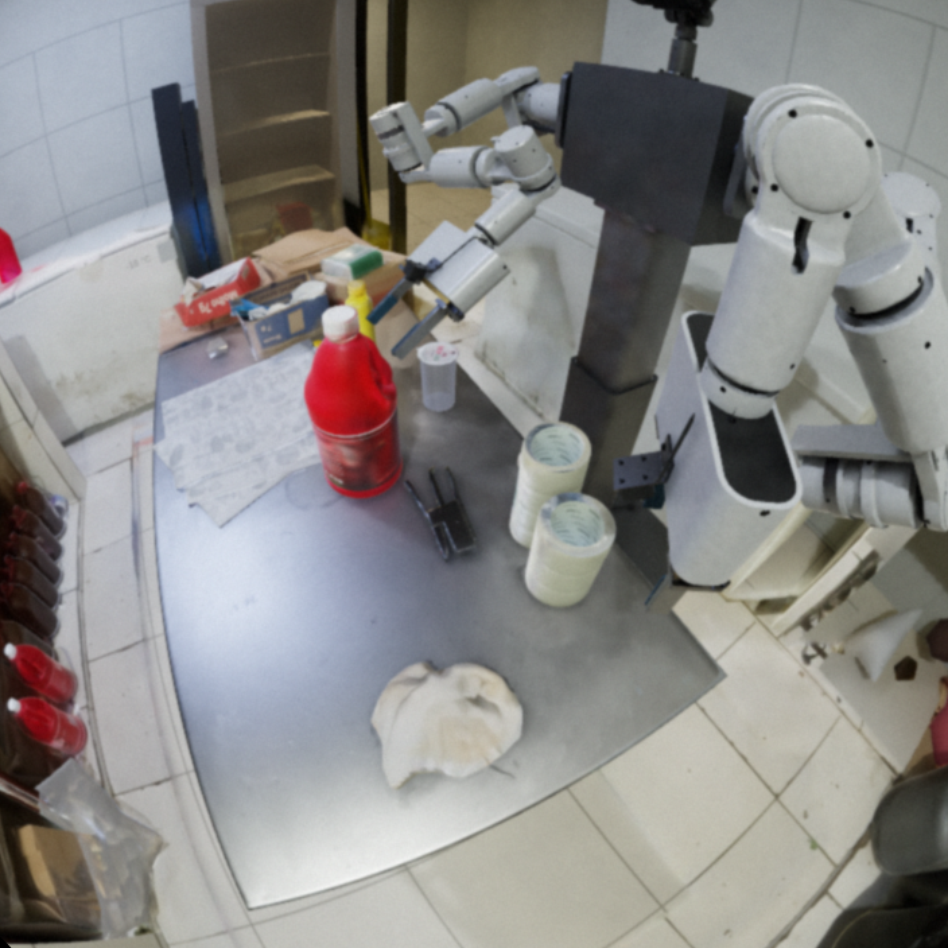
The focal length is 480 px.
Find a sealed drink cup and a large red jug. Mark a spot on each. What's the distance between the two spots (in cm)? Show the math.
Sealed drink cup: at (434, 393), depth ~ 87.6 cm
Large red jug: at (346, 373), depth ~ 58.6 cm
Offset in the image plane ~ 7.6 cm
Depth offset = 87.6 - 58.6 = 29.0 cm
Distance = sqrt(offset in the image plane**2 + depth offset**2) = sqrt(7.6**2 + 29.0**2) = 30.0 cm
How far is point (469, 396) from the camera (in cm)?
94.6
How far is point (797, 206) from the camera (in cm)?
15.9
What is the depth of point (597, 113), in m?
0.612
